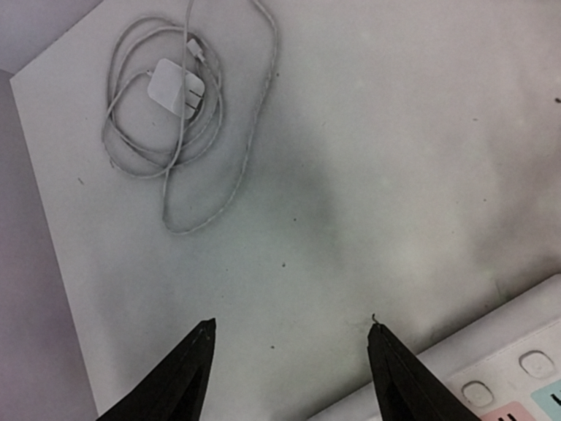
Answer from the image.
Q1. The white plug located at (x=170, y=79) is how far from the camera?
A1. about 21 centimeters

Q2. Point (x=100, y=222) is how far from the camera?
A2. about 29 centimeters

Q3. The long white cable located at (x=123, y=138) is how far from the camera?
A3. about 27 centimeters

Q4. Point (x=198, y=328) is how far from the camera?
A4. about 8 centimeters

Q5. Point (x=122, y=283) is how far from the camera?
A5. about 28 centimeters

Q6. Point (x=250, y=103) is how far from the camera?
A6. about 22 centimeters

